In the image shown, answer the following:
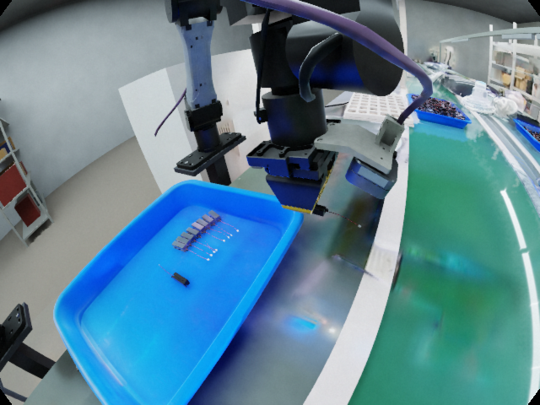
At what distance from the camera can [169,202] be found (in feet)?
1.301

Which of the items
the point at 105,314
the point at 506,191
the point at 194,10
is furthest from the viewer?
the point at 506,191

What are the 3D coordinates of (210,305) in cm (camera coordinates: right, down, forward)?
(-7.3, 12.6, 25.0)

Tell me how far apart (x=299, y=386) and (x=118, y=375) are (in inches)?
8.38

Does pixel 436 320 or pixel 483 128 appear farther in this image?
pixel 483 128

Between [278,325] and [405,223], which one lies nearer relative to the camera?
[278,325]

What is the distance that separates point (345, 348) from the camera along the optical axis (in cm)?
19.0

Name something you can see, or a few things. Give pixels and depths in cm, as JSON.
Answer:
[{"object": "blue tray", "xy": [145, 333], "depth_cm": 22.0}, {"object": "white conveyor rail", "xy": [385, 251], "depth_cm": 27.5}]

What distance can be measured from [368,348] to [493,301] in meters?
0.197

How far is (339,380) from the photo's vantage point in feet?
0.535

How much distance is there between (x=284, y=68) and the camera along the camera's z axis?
0.504ft

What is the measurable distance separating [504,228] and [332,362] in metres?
0.391

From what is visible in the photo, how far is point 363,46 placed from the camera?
0.089m

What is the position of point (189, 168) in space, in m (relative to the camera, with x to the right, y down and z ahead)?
(-0.189, -0.080, 0.503)

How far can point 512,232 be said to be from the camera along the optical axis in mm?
238

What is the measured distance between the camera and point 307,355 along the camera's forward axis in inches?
7.59

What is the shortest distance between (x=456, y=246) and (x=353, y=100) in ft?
2.486

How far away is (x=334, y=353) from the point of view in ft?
0.614
